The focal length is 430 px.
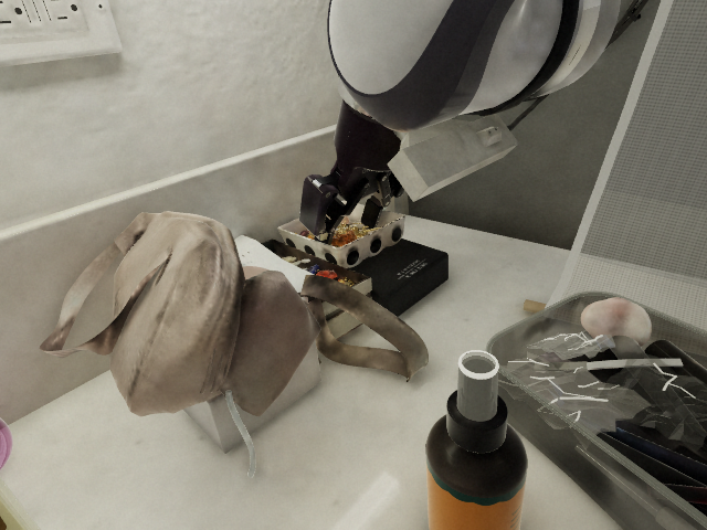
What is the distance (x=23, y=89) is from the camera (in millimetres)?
329

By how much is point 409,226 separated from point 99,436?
45.4 centimetres

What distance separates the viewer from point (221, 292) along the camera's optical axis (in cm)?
24.2

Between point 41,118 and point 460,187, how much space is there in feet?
1.619

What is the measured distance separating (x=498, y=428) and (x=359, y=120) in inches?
10.56

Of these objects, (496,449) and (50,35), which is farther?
(50,35)

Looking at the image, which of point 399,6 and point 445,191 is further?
point 445,191

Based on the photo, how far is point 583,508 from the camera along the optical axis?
25.8 centimetres

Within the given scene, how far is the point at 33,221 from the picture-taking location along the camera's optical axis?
35.0 cm

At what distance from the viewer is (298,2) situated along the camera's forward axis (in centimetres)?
49.1

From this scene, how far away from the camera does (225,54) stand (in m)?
0.443

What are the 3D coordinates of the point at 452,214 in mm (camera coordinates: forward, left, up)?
(654, -147, 75)

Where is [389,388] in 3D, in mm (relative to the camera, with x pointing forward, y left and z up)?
(356, -29, -101)

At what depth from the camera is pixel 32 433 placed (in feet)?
1.143

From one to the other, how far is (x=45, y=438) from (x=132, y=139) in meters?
0.267

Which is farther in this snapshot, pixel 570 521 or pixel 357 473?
pixel 357 473

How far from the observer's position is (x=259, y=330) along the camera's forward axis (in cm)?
26.7

